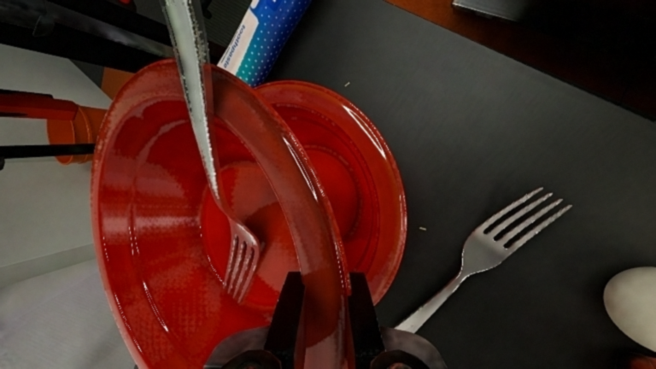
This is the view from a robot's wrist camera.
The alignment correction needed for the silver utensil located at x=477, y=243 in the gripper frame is 4.0 inches to the right and 0.4 inches down.
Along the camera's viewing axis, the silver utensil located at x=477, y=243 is 6.7 inches out.
